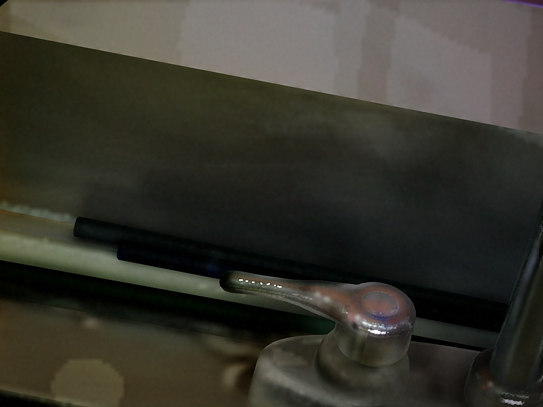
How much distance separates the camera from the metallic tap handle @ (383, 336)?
598mm
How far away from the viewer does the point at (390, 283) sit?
671mm
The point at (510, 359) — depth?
602mm
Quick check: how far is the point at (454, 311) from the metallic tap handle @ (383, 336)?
73mm
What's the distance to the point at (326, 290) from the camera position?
608mm
